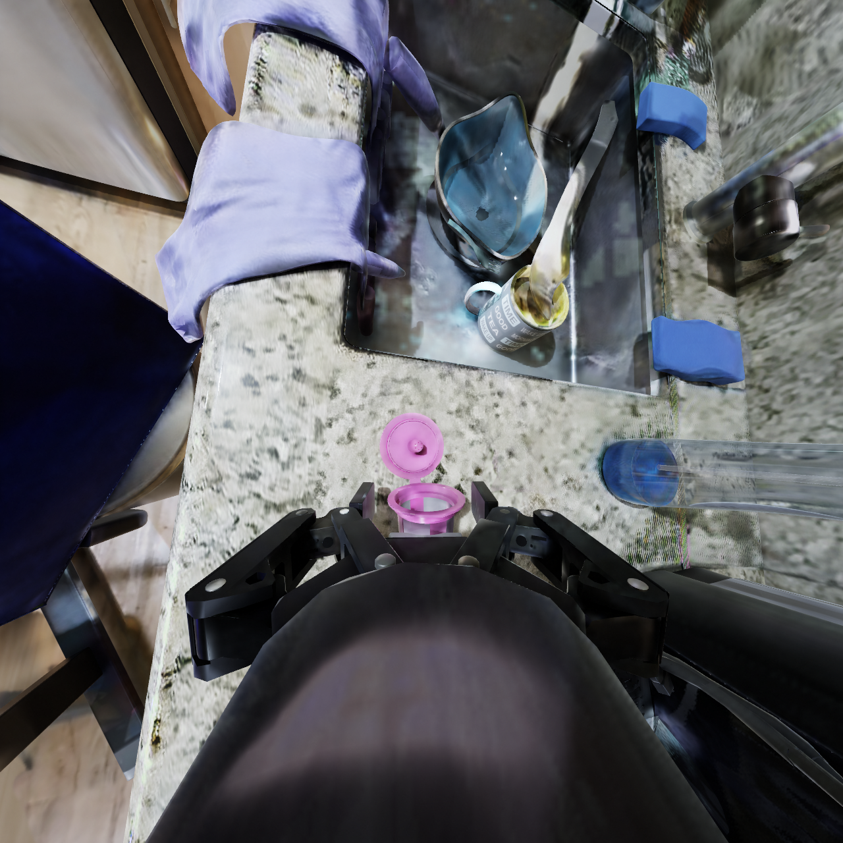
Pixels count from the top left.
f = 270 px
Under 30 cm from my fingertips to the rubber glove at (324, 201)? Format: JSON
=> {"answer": true}
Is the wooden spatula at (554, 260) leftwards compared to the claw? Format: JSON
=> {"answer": false}
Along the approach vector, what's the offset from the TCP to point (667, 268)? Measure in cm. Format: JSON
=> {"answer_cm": 17.1}
